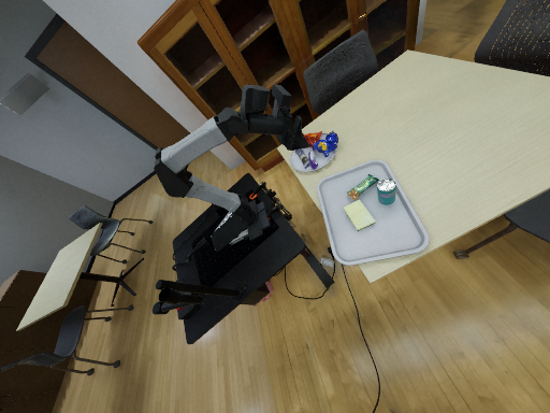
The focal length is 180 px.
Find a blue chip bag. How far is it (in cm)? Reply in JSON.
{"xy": [331, 140], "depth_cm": 89.8}
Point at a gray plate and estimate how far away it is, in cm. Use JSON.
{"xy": [324, 161], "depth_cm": 92.9}
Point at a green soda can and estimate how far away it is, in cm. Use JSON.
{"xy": [384, 185], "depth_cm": 62.1}
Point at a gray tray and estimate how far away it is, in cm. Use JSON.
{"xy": [404, 230], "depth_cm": 62.1}
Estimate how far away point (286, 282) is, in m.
1.476
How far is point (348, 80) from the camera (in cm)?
123.2
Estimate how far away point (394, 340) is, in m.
1.024
